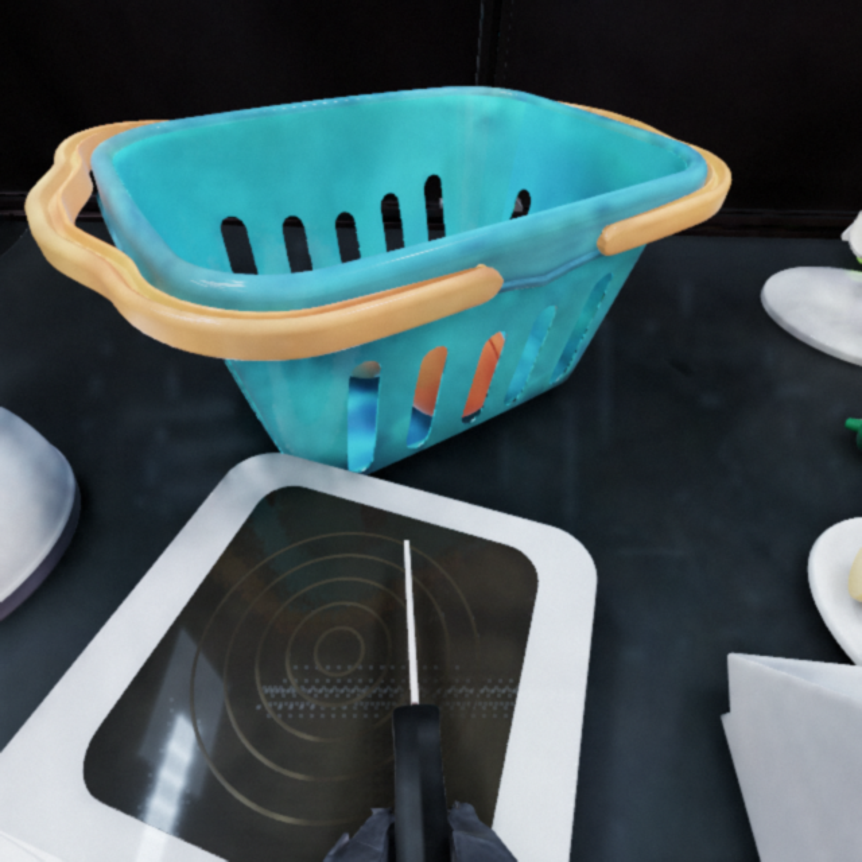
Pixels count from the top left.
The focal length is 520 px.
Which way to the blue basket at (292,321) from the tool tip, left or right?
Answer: left
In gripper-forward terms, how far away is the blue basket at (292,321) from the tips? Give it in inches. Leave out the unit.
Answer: 1.5
